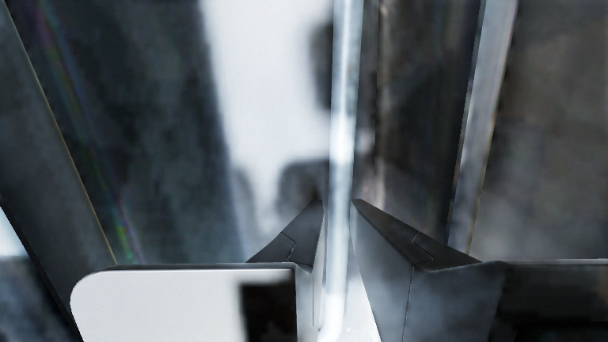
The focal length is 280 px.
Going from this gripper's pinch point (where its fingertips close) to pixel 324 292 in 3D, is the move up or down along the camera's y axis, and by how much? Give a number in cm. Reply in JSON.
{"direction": "down", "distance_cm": 4.0}

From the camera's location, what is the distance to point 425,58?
0.08m

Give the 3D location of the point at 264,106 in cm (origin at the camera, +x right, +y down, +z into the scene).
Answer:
(-1.3, -2.0, 8.9)

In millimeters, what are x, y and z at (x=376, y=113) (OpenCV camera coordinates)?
(27, -21, 104)

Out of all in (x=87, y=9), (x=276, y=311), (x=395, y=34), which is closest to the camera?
(x=276, y=311)

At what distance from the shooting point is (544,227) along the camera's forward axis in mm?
85

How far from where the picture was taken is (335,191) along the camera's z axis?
0.10 m

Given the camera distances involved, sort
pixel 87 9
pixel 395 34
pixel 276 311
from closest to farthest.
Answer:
pixel 276 311 → pixel 87 9 → pixel 395 34

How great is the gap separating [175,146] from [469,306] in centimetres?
8.0

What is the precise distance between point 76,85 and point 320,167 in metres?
0.07

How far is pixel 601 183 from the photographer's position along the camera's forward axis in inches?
2.83

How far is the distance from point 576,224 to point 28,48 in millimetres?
147

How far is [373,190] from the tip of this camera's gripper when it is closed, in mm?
20

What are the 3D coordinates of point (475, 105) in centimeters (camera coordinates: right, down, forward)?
(3.6, -1.4, 6.0)

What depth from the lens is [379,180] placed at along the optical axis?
0.367ft

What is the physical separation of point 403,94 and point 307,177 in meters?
0.04

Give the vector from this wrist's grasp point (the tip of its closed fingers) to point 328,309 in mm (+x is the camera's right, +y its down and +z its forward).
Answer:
(-1, 45, 15)

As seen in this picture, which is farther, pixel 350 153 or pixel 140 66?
pixel 350 153

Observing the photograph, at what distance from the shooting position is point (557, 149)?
0.08 metres

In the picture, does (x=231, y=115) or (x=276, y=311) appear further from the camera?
(x=231, y=115)

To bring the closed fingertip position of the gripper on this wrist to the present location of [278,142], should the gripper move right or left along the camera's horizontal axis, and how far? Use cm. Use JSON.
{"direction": "left", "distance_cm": 2.1}

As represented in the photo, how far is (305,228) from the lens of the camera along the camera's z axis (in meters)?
0.08

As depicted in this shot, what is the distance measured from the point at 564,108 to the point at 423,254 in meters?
0.06

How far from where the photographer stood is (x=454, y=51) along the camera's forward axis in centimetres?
6.9

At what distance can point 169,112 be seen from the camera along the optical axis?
8.0 centimetres

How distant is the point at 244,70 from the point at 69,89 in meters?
0.04
